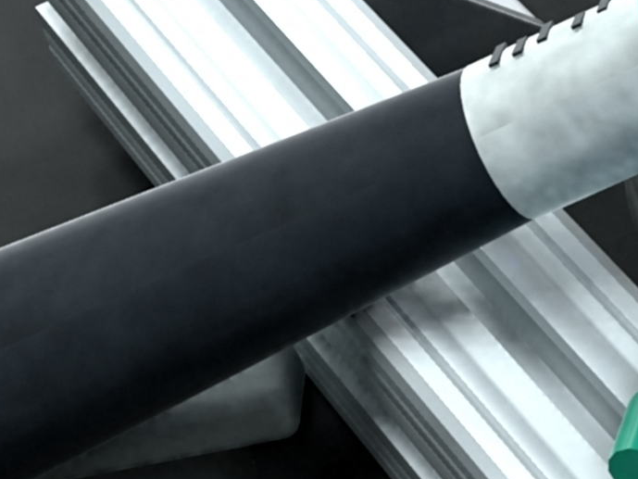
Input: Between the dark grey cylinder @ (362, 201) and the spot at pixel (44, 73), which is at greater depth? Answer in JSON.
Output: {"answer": "spot at pixel (44, 73)"}
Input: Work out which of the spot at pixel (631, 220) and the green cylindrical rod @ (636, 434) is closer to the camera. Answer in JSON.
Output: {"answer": "green cylindrical rod @ (636, 434)"}
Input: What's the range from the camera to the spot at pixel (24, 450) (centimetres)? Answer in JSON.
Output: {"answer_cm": 58.3}
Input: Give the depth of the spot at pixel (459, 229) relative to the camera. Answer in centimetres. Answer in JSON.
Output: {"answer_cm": 55.7}
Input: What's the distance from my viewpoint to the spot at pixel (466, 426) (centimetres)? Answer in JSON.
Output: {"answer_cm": 55.7}
